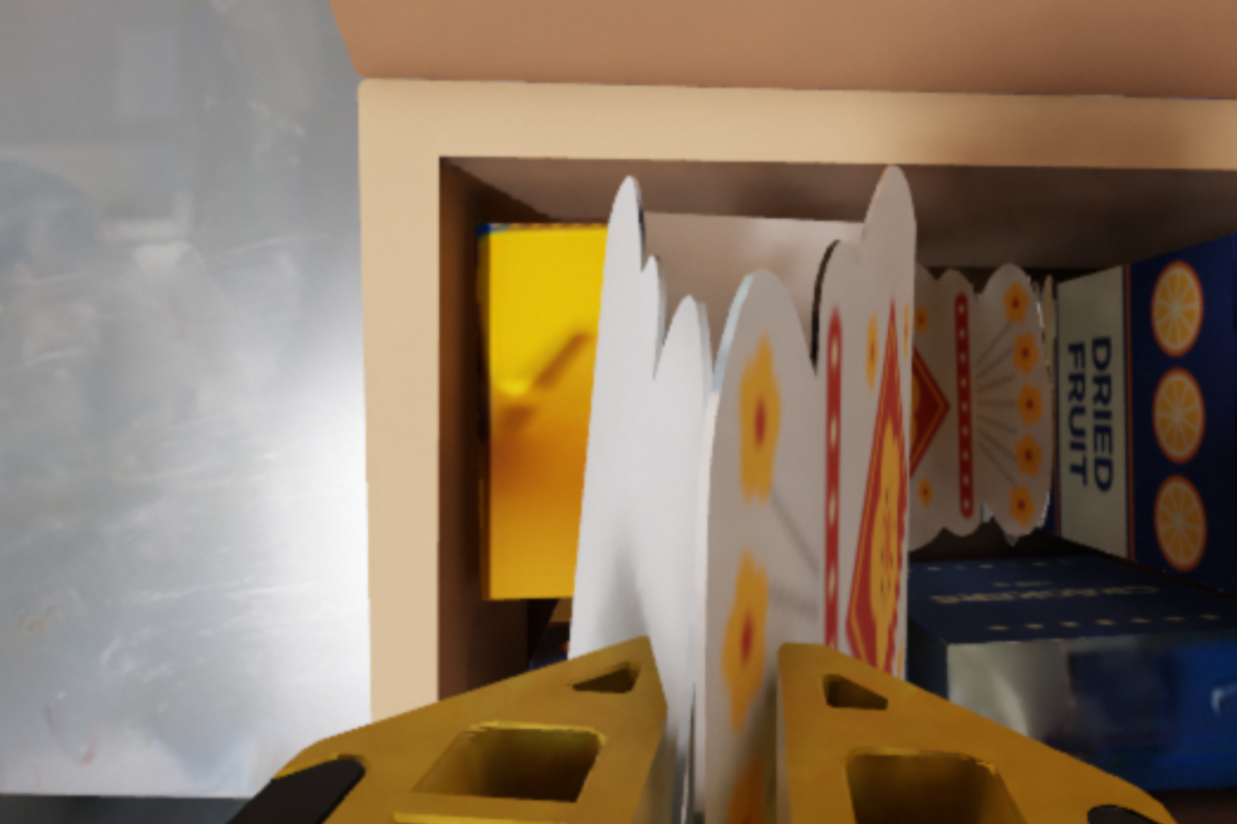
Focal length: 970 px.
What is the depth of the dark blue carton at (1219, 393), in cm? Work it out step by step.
Actual span ≈ 10.9 cm
Edge pixels: (1219, 238), (1219, 588)
Apparent span = 588 − 238 = 350 px
Depth = focal length × actual span ÷ apparent span = 970 × 10.9 ÷ 350 = 30.2 cm
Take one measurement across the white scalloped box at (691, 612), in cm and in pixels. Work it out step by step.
Actual span ≈ 6.3 cm
Edge pixels: (572, 610), (906, 618)
Apparent span = √((906 − 572)² + (618 − 610)²) = 334 px
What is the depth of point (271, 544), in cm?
43.3
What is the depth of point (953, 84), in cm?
25.6
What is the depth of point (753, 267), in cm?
18.0
